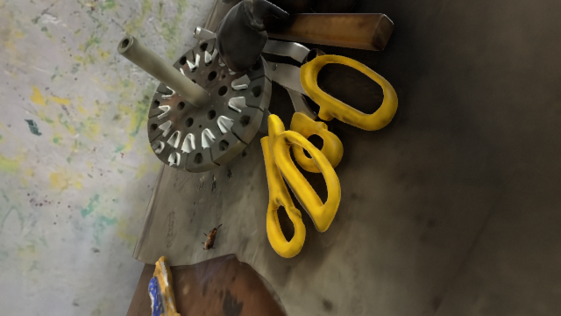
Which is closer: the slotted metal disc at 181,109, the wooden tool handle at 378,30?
The wooden tool handle.
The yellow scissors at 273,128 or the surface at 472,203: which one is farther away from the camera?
The yellow scissors at 273,128.
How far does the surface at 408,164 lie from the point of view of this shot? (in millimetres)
186 mm.
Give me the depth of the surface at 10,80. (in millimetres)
363 mm.
